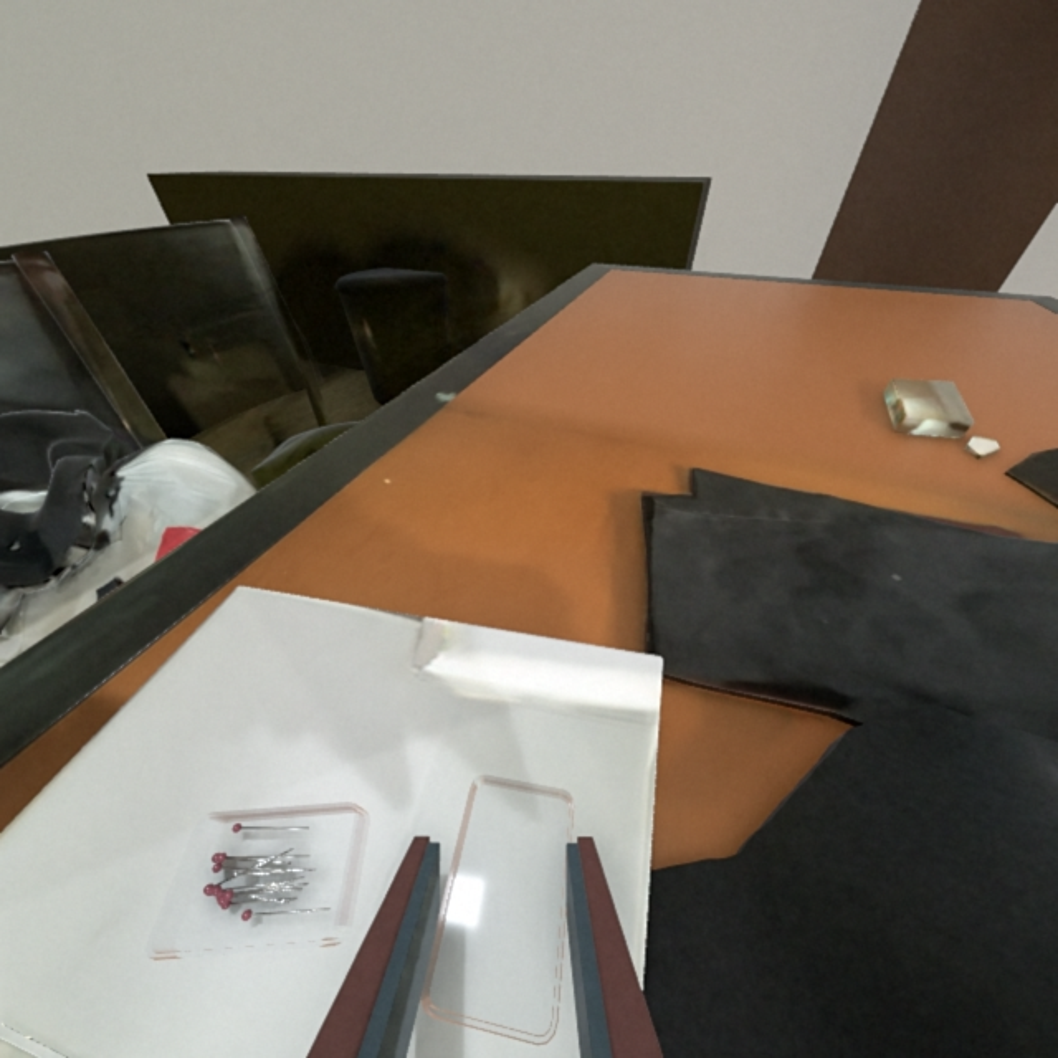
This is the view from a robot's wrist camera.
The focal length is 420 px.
What is the longest dimension of the small pin box seen at x=197, y=895? Around 5.2 cm.
distance camera the beige block Around 45.1 cm.
distance camera the small pin box seen at x=197, y=895 Around 12.3 cm.
